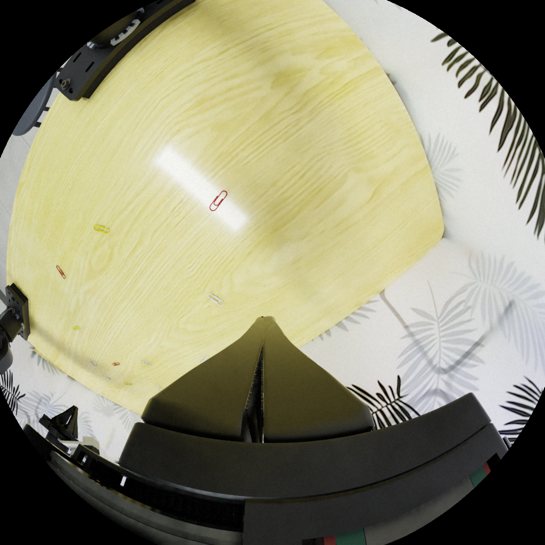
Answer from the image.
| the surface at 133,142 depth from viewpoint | 0.16 meters |
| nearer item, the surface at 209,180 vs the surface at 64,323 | the surface at 209,180 |
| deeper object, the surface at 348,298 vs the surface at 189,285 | the surface at 348,298 |
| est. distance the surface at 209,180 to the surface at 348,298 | 0.28 meters |
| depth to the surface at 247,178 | 0.21 meters |
